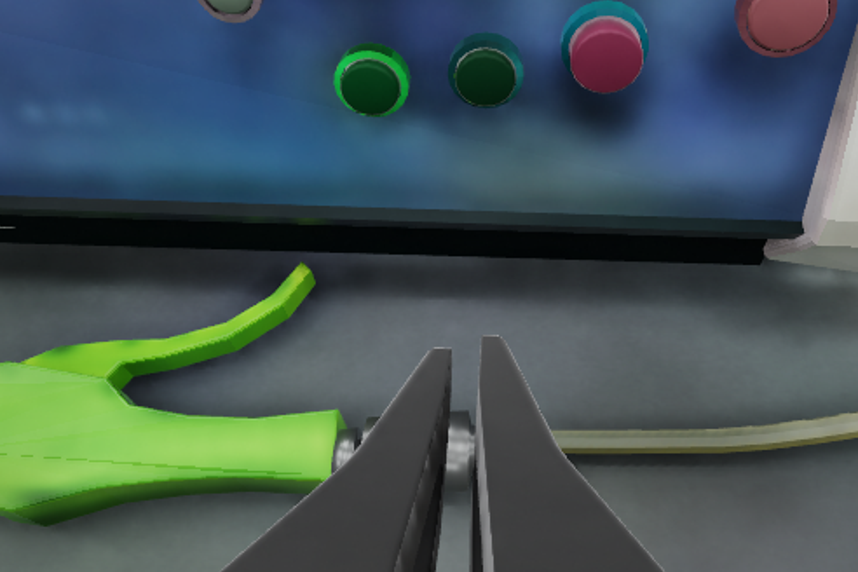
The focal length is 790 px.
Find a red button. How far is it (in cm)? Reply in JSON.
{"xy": [614, 39], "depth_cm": 18.0}
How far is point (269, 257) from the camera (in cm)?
29.3
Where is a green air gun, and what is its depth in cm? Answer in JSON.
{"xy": [27, 449], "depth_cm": 23.3}
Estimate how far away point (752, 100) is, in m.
0.210
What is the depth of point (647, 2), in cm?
19.4
